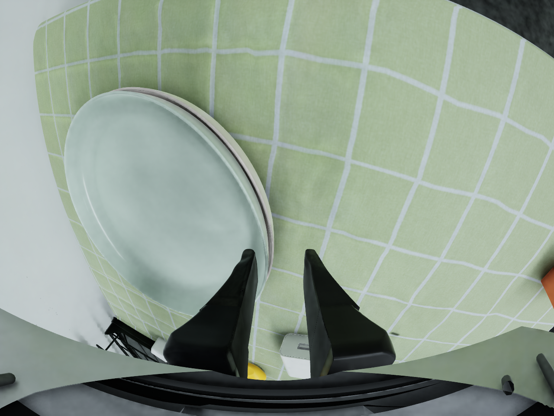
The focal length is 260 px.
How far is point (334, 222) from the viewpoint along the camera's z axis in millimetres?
153

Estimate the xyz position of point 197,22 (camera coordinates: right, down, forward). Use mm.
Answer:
(-44, -101, 111)

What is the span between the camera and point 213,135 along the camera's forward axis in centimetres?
11.8

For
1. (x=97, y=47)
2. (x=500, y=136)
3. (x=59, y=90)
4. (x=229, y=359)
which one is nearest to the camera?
(x=229, y=359)

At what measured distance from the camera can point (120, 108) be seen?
5.36 inches

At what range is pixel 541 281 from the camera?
12.2cm

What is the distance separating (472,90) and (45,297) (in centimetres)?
54.3

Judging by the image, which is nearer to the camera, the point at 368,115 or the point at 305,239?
the point at 368,115

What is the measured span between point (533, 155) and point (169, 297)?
0.965 ft

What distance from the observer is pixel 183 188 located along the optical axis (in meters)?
0.156

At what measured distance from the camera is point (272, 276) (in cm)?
19.5

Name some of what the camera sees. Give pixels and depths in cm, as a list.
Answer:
- pale green plate [140, 187]: 16.8 cm
- black dish rack [120, 346]: 44.0 cm

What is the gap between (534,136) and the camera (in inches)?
3.40

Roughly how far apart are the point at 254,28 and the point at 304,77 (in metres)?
0.037

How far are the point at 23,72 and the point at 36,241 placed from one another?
0.769 ft

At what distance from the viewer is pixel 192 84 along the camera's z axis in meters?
0.132

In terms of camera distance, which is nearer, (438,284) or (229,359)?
(229,359)

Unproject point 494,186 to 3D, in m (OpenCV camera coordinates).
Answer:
(0.122, -0.012, 0.109)
